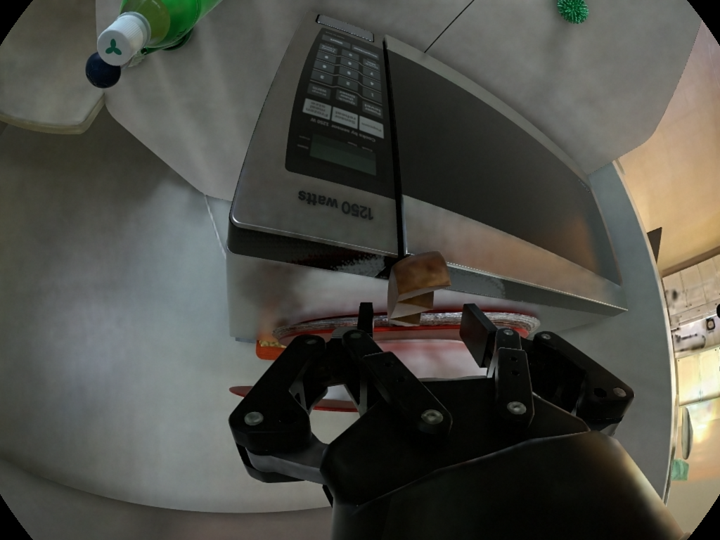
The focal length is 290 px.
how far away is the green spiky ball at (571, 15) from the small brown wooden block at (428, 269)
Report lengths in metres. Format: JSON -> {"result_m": 0.35}
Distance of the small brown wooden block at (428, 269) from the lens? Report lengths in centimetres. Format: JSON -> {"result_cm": 13}
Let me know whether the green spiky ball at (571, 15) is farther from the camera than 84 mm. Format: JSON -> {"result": true}
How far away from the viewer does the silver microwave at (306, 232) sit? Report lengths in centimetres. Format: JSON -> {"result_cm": 14}
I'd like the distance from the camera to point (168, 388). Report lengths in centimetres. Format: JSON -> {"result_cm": 44}
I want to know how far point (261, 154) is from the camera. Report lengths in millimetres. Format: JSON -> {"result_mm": 140}
